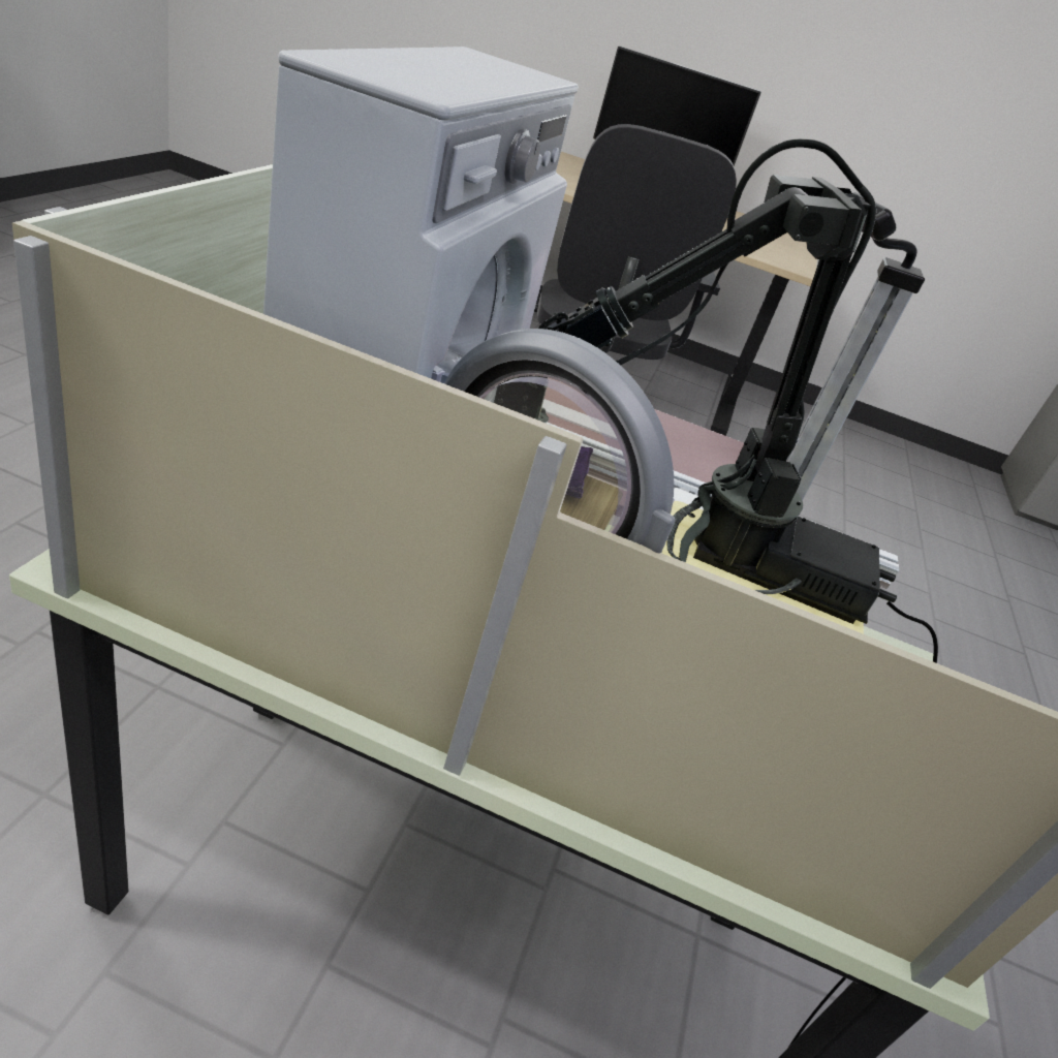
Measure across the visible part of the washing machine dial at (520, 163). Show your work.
Real size ≈ 4.5 cm
Opposite edges: (514, 183), (529, 136)
Size in pixels = sqrt((529 - 514)^2 + (183 - 136)^2) = 49 px
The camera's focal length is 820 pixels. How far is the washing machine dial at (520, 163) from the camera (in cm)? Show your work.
Depth = focal length * real size / size in pixels = 820 * 4.5 / 49 = 75.3 cm
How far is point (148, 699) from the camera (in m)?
1.715
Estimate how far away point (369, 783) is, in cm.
168.4
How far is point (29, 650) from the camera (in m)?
1.741
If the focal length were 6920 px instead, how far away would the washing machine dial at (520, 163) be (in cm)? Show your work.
Depth = focal length * real size / size in pixels = 6920 * 4.5 / 49 = 635.5 cm
